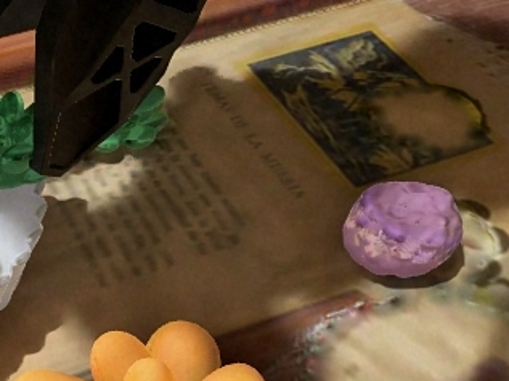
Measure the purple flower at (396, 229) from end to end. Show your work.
Physical span ≈ 2.7 cm
Edge pixels: (342, 229), (464, 229)
Span in pixels = 464 - 342 = 122 px
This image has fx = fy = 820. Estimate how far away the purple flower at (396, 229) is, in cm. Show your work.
Distance from the camera = focal length × physical span / span in pixels = 820 × 2.7 / 122 = 18.1 cm
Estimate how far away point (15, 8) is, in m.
0.357
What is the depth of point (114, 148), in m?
0.219
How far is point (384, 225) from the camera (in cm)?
18.4
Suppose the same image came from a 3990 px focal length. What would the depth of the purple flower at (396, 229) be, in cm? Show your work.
Distance from the camera = focal length × physical span / span in pixels = 3990 × 2.7 / 122 = 88.3 cm
